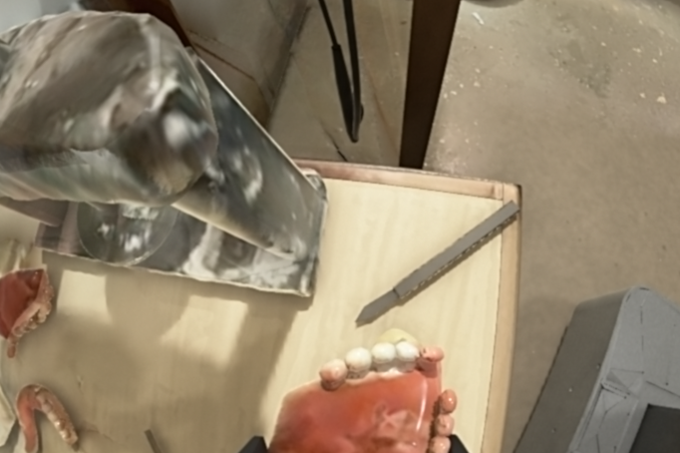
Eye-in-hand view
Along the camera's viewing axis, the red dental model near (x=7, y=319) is 15.0 cm out.
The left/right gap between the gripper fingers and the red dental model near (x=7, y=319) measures 21.0 cm left.
